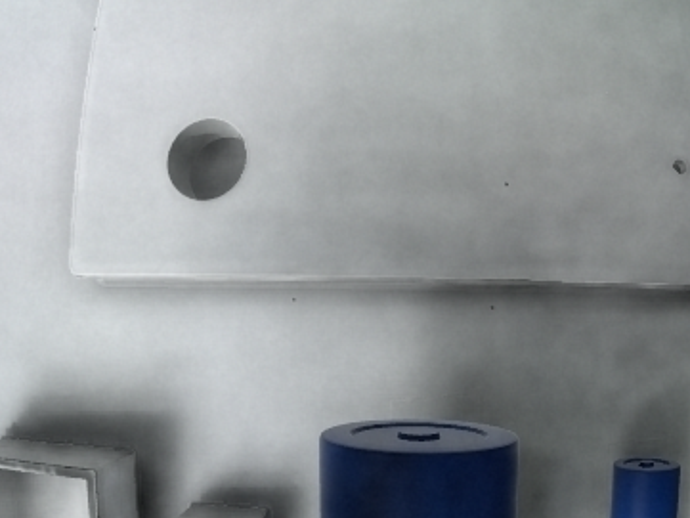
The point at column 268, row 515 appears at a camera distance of 5 inches.
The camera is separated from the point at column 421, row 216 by 5 inches.
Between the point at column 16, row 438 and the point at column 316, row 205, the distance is 4 inches.
